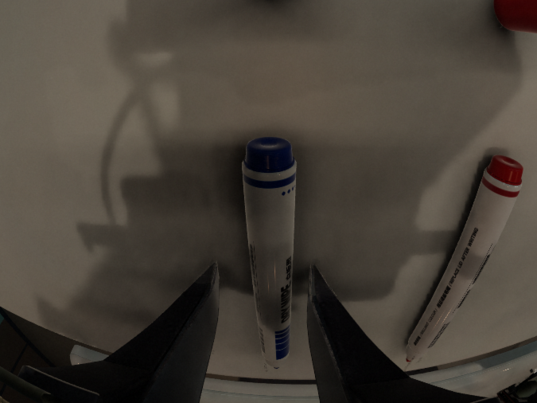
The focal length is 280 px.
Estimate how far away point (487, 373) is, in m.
0.223
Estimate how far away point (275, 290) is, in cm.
9.6
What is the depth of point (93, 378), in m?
0.041
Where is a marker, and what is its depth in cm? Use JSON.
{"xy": [266, 185], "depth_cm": 7.5}
